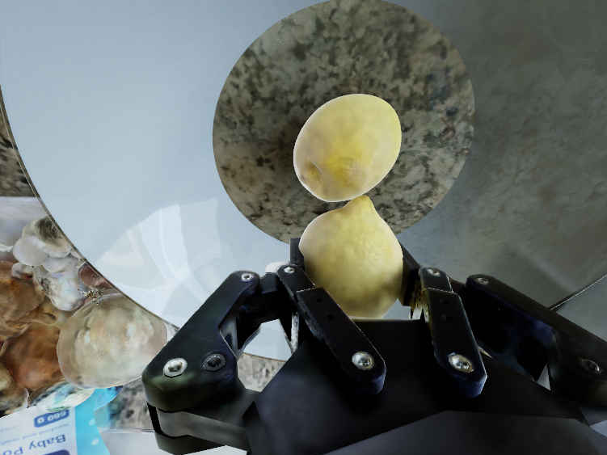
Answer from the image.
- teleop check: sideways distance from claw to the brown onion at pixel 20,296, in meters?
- left: 0.273 m
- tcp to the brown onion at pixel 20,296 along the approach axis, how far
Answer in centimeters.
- roughly 5.9 cm
